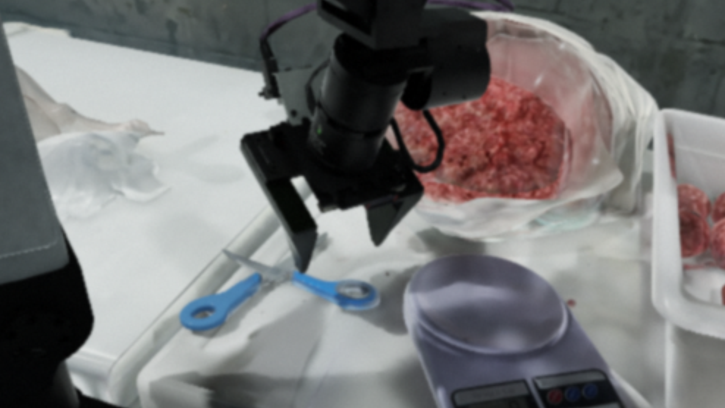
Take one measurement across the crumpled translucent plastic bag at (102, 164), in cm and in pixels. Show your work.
True size ~ 8.5 cm
Endpoints: (93, 132), (113, 202)
Size in pixels = sqrt((113 - 93)**2 + (202 - 132)**2) = 73 px
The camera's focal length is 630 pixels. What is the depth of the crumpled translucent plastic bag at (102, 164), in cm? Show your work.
Distance from the camera = focal length * true size / size in pixels = 630 * 8.5 / 73 = 73.4 cm
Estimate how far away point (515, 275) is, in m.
0.62
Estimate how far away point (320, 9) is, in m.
0.46
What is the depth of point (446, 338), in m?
0.54
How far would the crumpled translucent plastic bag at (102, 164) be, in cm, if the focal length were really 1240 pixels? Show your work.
Distance from the camera = focal length * true size / size in pixels = 1240 * 8.5 / 73 = 144.4 cm
